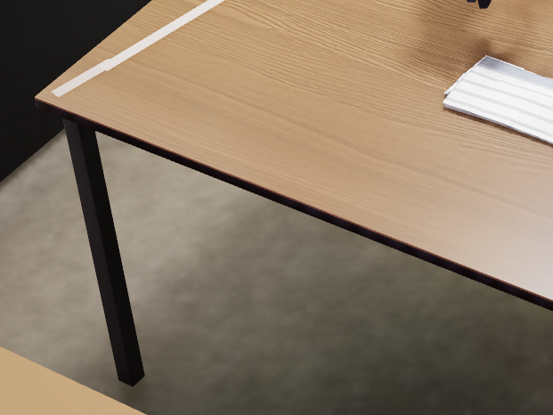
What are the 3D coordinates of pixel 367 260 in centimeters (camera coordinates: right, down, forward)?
(19.0, 11.1, 533.9)

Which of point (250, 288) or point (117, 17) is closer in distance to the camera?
point (250, 288)

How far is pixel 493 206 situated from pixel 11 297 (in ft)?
4.740

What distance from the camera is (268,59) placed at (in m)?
4.685

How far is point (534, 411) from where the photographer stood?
16.198ft

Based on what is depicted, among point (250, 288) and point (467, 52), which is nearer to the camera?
point (467, 52)

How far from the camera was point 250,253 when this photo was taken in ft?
17.717

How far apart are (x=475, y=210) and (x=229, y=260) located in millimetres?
1193

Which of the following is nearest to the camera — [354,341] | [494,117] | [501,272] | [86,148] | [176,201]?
[501,272]

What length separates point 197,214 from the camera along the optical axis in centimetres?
552.2

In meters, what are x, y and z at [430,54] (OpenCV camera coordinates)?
(0.280, -0.278, 4.638)

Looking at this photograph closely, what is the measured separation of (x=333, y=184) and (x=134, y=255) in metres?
1.140

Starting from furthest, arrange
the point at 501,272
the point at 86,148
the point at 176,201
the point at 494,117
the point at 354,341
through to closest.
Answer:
1. the point at 176,201
2. the point at 354,341
3. the point at 86,148
4. the point at 494,117
5. the point at 501,272

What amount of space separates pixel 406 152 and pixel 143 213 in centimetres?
123.6

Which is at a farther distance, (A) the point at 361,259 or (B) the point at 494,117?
(A) the point at 361,259

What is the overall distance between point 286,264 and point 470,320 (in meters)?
0.435

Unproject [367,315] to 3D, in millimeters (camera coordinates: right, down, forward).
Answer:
(186, 221, 5206)

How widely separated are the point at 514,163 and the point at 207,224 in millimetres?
1255

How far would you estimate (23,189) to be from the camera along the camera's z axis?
5.659 m

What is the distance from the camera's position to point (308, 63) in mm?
4660

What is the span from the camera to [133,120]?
4588mm

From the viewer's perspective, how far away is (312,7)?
4.795m

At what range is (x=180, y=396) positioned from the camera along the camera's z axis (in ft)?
16.681
